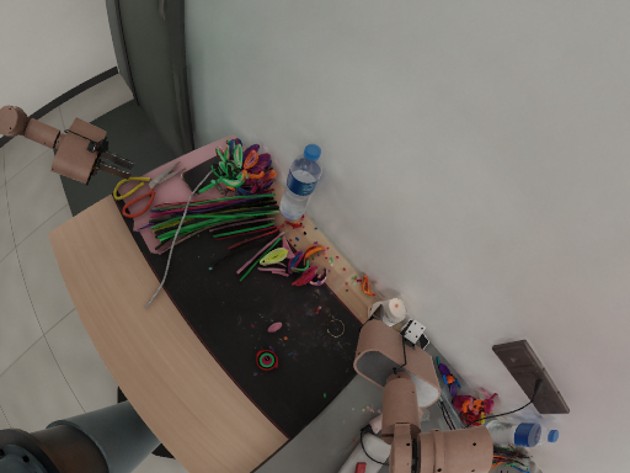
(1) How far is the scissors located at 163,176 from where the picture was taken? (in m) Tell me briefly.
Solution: Somewhere near 0.623 metres.
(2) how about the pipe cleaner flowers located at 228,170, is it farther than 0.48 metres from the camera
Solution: Yes
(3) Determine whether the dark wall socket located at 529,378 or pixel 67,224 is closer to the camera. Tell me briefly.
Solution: The dark wall socket located at 529,378 is nearer.
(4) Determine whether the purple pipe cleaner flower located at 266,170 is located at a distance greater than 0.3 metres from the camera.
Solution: Yes
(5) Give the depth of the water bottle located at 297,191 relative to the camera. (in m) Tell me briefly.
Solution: 0.563 metres from the camera.
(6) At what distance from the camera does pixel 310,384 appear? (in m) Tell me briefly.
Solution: Maybe 0.524 metres.
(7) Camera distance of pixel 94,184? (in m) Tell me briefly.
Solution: Its depth is about 1.286 metres.
